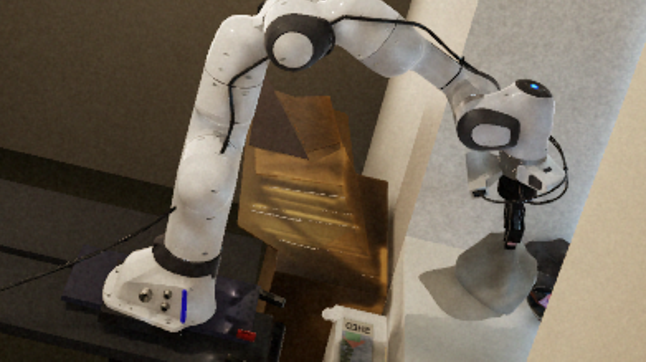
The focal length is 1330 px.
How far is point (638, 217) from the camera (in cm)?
138.2
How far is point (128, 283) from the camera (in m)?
2.563
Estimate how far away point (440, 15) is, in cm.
339.4
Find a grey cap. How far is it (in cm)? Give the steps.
Position in the image: (476, 295)
Opposite edges: (466, 250), (503, 314)
Size in pixels = sqrt((503 - 466)^2 + (314 - 250)^2) = 74 px
Real size: about 14.4 cm
Distance = focal length * real size / size in pixels = 1330 * 14.4 / 74 = 258.8 cm
